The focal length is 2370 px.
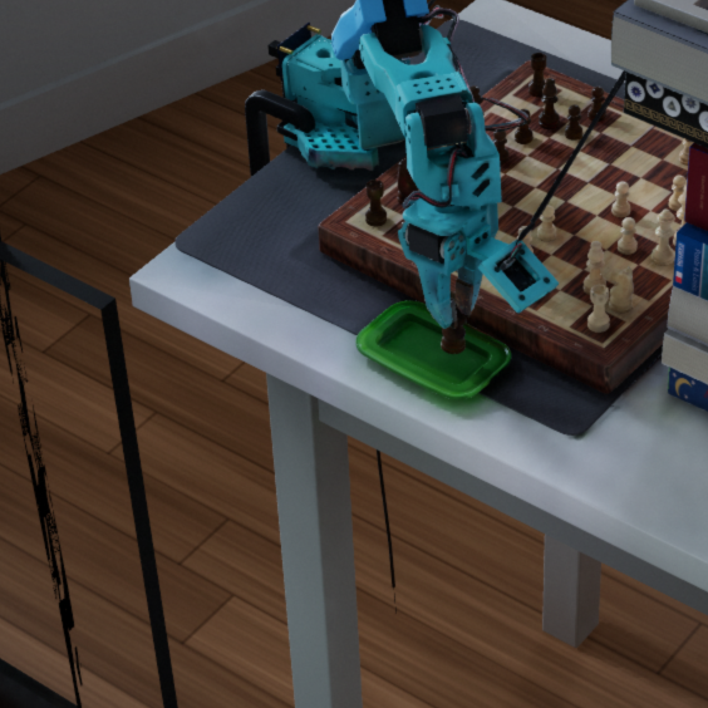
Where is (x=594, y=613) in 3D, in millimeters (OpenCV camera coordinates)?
(259, 279, 2555)

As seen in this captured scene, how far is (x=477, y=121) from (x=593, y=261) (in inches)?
7.17

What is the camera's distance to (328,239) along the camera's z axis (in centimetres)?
188.5

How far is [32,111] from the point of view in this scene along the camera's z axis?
3187 mm

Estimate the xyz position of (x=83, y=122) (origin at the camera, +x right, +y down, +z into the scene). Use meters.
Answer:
(-0.370, -0.317, 3.250)

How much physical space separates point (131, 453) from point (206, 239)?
22.0 cm

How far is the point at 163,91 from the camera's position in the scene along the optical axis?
10.836ft

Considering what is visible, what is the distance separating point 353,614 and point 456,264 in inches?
18.97

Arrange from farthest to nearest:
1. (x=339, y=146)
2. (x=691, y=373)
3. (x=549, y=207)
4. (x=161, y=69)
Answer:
(x=161, y=69) > (x=339, y=146) > (x=549, y=207) > (x=691, y=373)

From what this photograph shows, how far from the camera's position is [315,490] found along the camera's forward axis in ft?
6.347

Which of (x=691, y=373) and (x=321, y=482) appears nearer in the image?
(x=691, y=373)

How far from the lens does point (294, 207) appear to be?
1948 millimetres

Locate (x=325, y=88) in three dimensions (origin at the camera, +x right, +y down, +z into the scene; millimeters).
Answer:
(-23, -219, 1961)

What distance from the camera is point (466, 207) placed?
5.593 feet

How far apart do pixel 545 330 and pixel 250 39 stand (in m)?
1.645

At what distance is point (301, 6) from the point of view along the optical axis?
11.044ft

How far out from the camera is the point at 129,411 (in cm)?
200.2

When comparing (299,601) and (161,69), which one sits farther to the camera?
(161,69)

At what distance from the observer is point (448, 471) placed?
182.1 centimetres

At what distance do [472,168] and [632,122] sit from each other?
33.0 centimetres

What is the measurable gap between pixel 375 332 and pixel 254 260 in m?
0.140

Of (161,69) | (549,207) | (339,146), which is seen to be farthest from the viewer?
(161,69)
